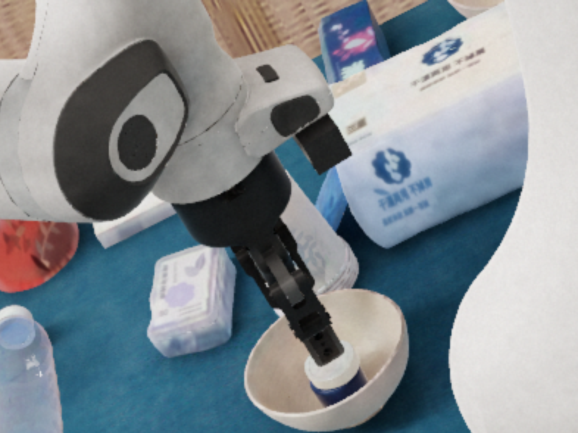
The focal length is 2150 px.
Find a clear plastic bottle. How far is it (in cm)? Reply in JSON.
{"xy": [11, 377], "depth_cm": 162.2}
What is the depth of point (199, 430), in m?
1.576
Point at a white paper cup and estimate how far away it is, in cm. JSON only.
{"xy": [327, 251], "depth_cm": 158.9}
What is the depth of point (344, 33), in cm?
177.3
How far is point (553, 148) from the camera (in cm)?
88.4
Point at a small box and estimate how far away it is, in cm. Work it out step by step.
Position in the image: (178, 320)
Edges: (150, 297), (232, 305)
Size in the image = √((232 - 150)² + (305 - 297)²) = 82 px
Real size ≈ 6.4 cm
Depth = focal length · real size / size in the image = 2150 · 6.4 / 82 = 167.8 cm
